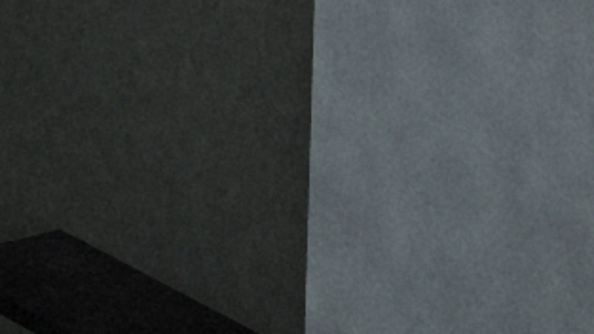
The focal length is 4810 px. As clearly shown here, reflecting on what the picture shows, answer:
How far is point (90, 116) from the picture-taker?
4.13m

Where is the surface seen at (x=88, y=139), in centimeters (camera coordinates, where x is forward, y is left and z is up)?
(413.8, 18.0, 2.4)

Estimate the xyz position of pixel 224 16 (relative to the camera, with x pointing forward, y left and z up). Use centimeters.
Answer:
(393.9, 5.9, 12.4)

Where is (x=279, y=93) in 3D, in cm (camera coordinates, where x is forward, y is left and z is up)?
(389.7, 1.4, 5.9)

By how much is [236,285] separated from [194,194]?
87 millimetres

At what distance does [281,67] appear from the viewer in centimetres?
388.8

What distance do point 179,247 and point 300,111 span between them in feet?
0.77

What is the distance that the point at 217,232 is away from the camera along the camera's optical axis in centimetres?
400.7

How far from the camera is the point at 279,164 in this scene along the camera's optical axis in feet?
12.85

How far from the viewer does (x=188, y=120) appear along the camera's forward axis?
4010 mm

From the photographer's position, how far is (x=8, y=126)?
423.7cm

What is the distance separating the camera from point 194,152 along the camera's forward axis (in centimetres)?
401.2

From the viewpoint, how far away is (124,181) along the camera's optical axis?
161.63 inches

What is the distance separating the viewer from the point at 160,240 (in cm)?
407.8
